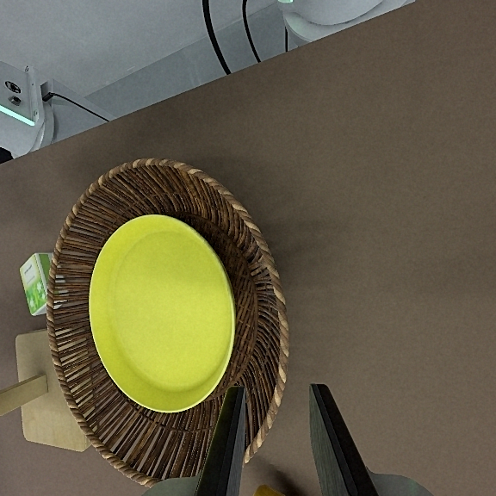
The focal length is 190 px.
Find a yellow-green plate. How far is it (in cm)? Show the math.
Pixel: (167, 299)
Edge pixels: (162, 215), (162, 412)
Apparent size = 412 - 215 = 197 px
Real size ~ 18.8 cm
Distance from the camera = focal length * real size / apparent size = 190 * 18.8 / 197 = 18.1 cm
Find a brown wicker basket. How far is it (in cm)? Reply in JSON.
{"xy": [236, 271], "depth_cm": 18.1}
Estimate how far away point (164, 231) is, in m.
0.203
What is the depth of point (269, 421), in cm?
12.2
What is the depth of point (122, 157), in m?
0.249
